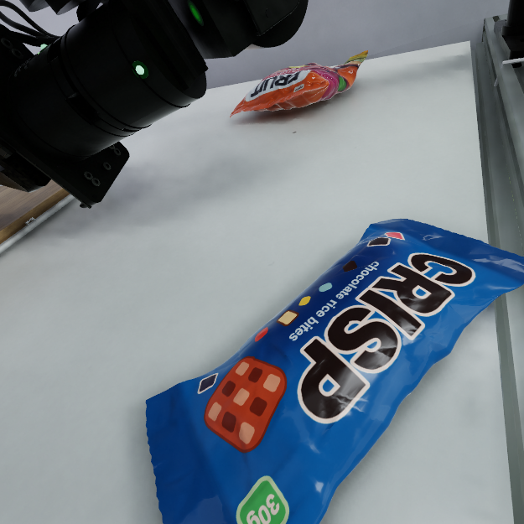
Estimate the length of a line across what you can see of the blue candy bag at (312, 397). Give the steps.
Real size ~ 13.2 cm
Edge pixels: (161, 517), (503, 249)
Size in the image = sqrt((503 - 161)**2 + (517 - 249)**2) = 434 px
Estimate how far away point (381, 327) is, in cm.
9.2
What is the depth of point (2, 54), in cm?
19.0
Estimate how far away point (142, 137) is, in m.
0.46
